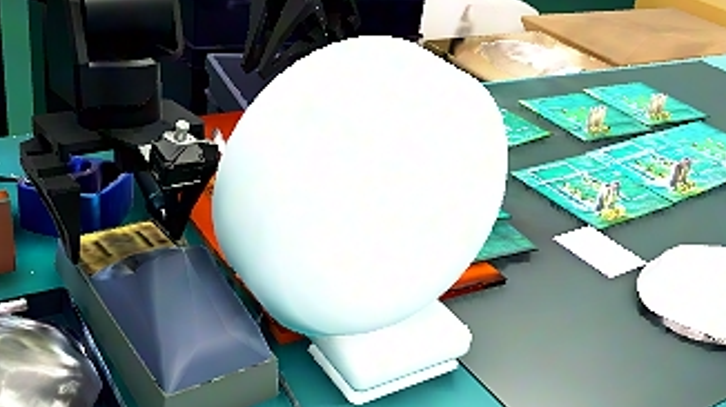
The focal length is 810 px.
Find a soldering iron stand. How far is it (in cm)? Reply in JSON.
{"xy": [134, 303], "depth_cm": 51.0}
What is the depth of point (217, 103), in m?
1.570
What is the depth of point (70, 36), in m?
0.501
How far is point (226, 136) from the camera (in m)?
0.837
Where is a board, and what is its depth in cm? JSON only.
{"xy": [589, 201], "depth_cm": 82.9}
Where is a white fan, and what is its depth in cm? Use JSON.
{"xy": [326, 221], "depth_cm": 47.1}
